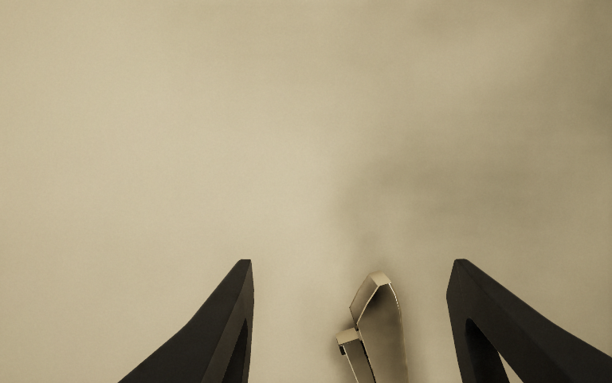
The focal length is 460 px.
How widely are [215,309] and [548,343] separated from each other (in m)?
0.06

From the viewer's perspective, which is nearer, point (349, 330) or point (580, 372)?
point (580, 372)

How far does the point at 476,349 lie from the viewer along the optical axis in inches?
4.20

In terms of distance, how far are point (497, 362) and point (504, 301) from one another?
0.070ft

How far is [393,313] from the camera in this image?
6.17 inches

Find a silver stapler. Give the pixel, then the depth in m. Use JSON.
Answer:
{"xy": [390, 357], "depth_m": 0.159}

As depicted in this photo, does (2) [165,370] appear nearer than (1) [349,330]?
Yes

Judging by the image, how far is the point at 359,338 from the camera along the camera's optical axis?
0.534ft

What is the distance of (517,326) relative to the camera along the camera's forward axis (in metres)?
0.08

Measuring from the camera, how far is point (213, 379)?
3.00 inches

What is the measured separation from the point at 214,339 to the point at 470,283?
6.0 centimetres

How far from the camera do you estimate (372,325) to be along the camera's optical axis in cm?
15.7

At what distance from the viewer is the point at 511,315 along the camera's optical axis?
87 mm

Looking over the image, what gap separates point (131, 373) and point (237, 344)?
4.0 cm

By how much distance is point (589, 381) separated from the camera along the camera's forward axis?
0.223 ft

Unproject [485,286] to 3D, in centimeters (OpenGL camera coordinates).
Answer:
(3.9, -2.1, -9.9)

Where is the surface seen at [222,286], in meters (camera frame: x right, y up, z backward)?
(-0.018, -0.021, -0.100)
